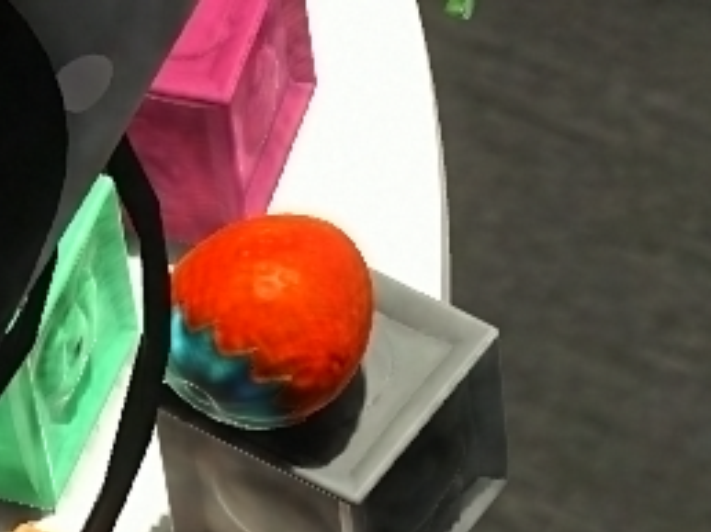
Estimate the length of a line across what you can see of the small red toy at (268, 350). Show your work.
Physical size ≈ 4.4 cm
Opposite edges: (264, 429), (277, 215)
Apparent size = √((277 - 264)² + (429 - 215)²) = 214 px
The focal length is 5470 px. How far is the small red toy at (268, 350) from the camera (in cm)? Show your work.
Distance from the camera = focal length · physical size / apparent size = 5470 · 4.4 / 214 = 112.5 cm
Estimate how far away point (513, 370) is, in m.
2.165
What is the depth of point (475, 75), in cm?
226.0
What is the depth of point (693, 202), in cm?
221.0
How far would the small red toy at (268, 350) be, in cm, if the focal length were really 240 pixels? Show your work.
Distance from the camera = focal length · physical size / apparent size = 240 · 4.4 / 214 = 4.9 cm
